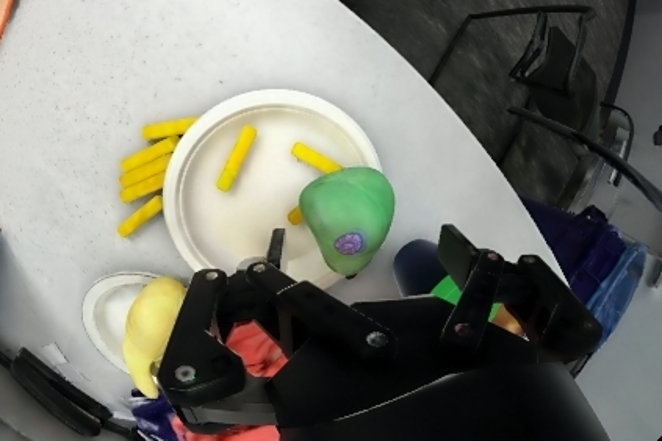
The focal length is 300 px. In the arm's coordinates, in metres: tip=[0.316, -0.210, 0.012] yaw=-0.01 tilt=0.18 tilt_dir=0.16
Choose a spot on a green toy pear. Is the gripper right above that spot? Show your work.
Green toy pear: pixel (360, 208)
Spot straight below the gripper: (355, 224)
Gap right in the image ≈ 0.005 m
Gap up in the image ≈ 0.009 m
Image right, in the arm's axes = (cos(yaw), sin(yaw)) = (cos(-0.01), sin(-0.01)) = (1.000, -0.010)
Image up, in the arm's axes = (-sin(yaw), cos(yaw)) = (0.010, 1.000)
Move = gap right × image right + gap up × image up = 0.005 × (1.000, -0.010) + 0.009 × (0.010, 1.000) = (0.005, 0.009) m
Target = tip + move = (0.316, -0.210) + (0.005, 0.009) = (0.321, -0.201) m
Distance to move = √(0.005² + 0.009²) = 0.010 m
Lined up (within 0.02 m)? 0.010 < 0.02, so yes
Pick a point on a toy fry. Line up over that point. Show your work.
Toy fry: pixel (327, 164)
Spot straight below the gripper: (355, 224)
Gap right in the image ≈ -0.003 m
Gap up in the image ≈ 0.026 m
Image right, in the arm's axes = (cos(yaw), sin(yaw)) = (cos(-0.01), sin(-0.01)) = (1.000, -0.010)
Image up, in the arm's axes = (-sin(yaw), cos(yaw)) = (0.010, 1.000)
Move = gap right × image right + gap up × image up = -0.003 × (1.000, -0.010) + 0.026 × (0.010, 1.000) = (-0.003, 0.026) m
Target = tip + move = (0.316, -0.210) + (-0.003, 0.026) = (0.313, -0.184) m
Distance to move = √((-0.003)² + 0.026²) = 0.026 m
Lined up already (within 0.02 m)? 0.026 ≥ 0.02, so no
